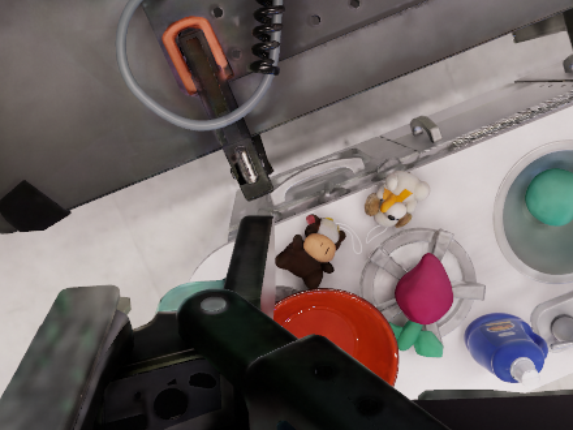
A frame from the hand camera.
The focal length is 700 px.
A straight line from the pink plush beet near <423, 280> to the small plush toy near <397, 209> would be 79 mm long.
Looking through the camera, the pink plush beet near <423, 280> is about 711 mm away.
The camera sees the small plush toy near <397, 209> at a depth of 722 mm.
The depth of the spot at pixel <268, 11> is 363 mm.
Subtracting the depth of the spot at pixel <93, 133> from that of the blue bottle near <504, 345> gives 281 mm.
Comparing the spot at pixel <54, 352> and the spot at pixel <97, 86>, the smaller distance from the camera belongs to the spot at pixel <54, 352>.
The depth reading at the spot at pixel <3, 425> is 87 mm.
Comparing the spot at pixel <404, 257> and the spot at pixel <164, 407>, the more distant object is the spot at pixel <404, 257>.
